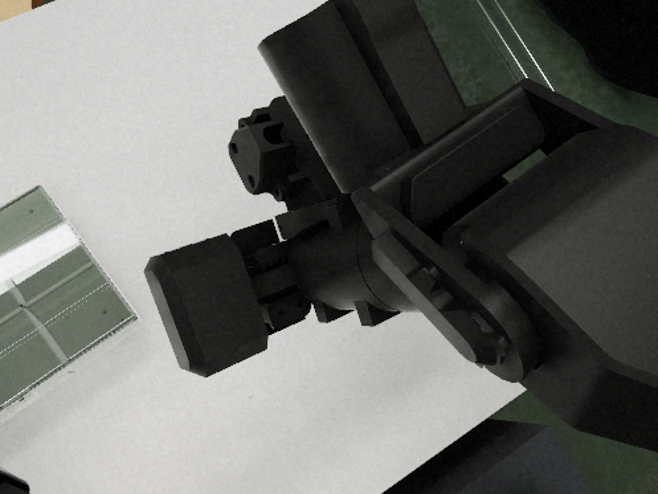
<question>I want to know how far the surface at (591, 413) is from the camera. (in inches) Answer in a sentence.</question>
<answer>Looking through the camera, the surface at (591, 413) is about 5.7 inches away.</answer>
<question>Say the depth of the surface at (409, 190). (in inches) Answer in a sentence.</question>
<answer>The surface at (409, 190) is at a depth of 6.8 inches.</answer>
<question>Estimate the distance between the camera and the surface at (612, 478). (in inches) Answer in a sentence.</question>
<answer>Measured from the camera, the surface at (612, 478) is 41.4 inches away.</answer>
<question>Depth check: is the surface at (290, 40) in front of the surface at (452, 493) from the camera's point of view? Yes or no?</question>
<answer>yes</answer>
<question>does the surface at (335, 315) exceed 20 inches in distance from the camera
Yes or no?</question>
<answer>no</answer>
<question>How far away from the viewer does the surface at (276, 252) sit, in inches? Answer in a sentence.</question>
<answer>The distance between the camera and the surface at (276, 252) comes out to 11.6 inches.</answer>
